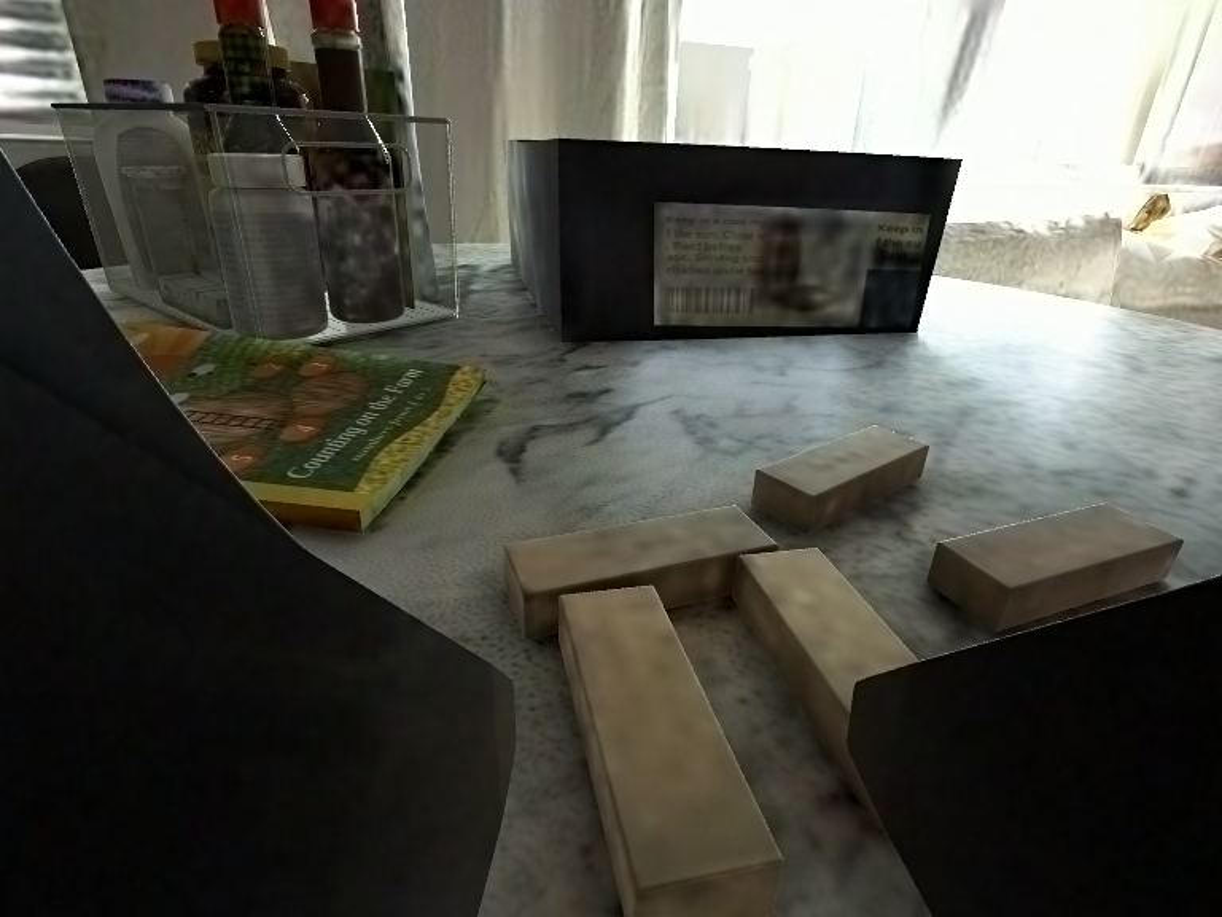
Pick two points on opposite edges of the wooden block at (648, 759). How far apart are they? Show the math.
True size ≈ 2.8 cm
Opposite edges: (590, 773), (727, 741)
Size in pixels = √((727 - 590)² + (773 - 741)²) = 141 px
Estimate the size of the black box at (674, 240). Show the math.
True size ≈ 32.2 cm
Opposite edges: (511, 240), (941, 240)
Size in pixels = 941 - 511 = 430 px
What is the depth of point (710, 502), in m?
0.245
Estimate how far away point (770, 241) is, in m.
0.426
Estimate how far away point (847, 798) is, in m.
0.135
